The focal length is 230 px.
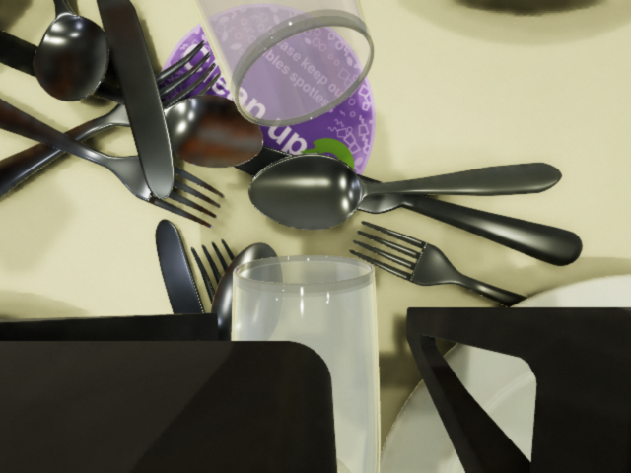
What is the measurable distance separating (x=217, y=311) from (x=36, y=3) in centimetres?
19.7

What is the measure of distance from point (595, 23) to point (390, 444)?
25.7 cm

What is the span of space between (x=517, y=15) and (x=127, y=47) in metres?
0.213

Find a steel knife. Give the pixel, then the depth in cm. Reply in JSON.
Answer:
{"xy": [148, 134], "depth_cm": 12.6}

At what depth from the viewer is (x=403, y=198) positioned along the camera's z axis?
131 mm

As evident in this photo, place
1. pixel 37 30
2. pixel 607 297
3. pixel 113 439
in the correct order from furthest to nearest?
1. pixel 37 30
2. pixel 607 297
3. pixel 113 439

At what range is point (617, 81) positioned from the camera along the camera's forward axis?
0.423 ft

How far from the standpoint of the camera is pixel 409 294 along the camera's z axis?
139 millimetres

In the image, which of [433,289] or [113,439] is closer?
[113,439]

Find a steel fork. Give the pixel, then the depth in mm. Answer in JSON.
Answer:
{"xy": [433, 264], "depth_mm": 134}

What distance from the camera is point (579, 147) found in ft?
0.432

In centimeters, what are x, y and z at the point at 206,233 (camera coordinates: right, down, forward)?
(-6.3, -0.2, 13.9)

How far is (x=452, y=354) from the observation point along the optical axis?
11.5cm

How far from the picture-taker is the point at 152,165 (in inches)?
4.97

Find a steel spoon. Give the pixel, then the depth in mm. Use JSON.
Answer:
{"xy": [65, 41], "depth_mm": 131}

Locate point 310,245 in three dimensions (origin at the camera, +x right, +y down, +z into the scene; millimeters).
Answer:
(-3, 6, 138)

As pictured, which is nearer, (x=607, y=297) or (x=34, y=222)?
(x=607, y=297)

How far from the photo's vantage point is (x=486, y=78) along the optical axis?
131 millimetres

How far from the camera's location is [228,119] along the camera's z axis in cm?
12.3

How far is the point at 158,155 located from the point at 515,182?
0.198 meters
